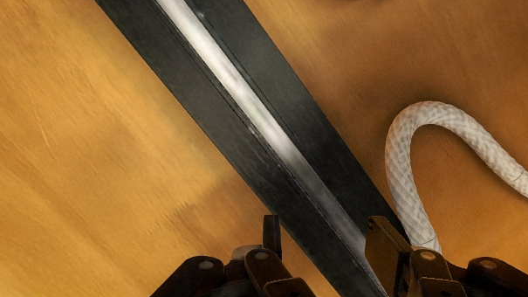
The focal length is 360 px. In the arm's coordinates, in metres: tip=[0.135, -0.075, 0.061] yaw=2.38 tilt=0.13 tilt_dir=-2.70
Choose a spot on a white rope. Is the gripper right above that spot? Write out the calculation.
White rope: at (417, 237)
Where the gripper would land: (299, 199)
Offset right in the picture ~ 0.079 m
Offset up in the picture ~ -0.024 m
Picture right, in the arm's axes = (cos(yaw), sin(yaw)) = (cos(2.38), sin(2.38)) = (-0.724, 0.690)
Picture up, in the arm's axes = (-sin(yaw), cos(yaw)) = (-0.690, -0.724)
Move = offset right * picture right + offset up * picture up = 0.079 * (-0.724, 0.690) + (-0.024) * (-0.690, -0.724) = (-0.041, 0.072) m
New position = tip + move = (0.135, -0.075) + (-0.041, 0.072) = (0.094, -0.003) m
Length of the move = sqrt((-0.041)**2 + 0.072**2) = 0.083 m
Lined up (within 0.02 m)? 0.083 >= 0.02, so no
